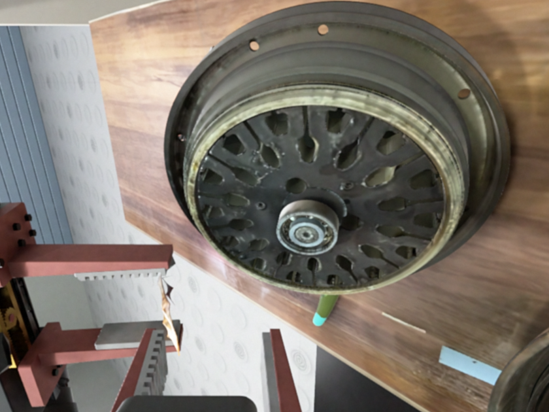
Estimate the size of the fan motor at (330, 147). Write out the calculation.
Physical size ~ 17.8 cm
Endpoints: (183, 212), (488, 79)
Size in pixels = sqrt((488 - 183)**2 + (212 - 79)**2) = 333 px
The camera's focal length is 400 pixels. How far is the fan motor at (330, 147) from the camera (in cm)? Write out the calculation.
Depth = focal length * physical size / size in pixels = 400 * 17.8 / 333 = 21.4 cm
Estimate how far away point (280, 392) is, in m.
0.12
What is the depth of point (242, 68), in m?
0.21
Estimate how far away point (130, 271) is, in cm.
17.7
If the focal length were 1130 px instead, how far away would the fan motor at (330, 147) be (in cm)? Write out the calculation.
Depth = focal length * physical size / size in pixels = 1130 * 17.8 / 333 = 60.4 cm
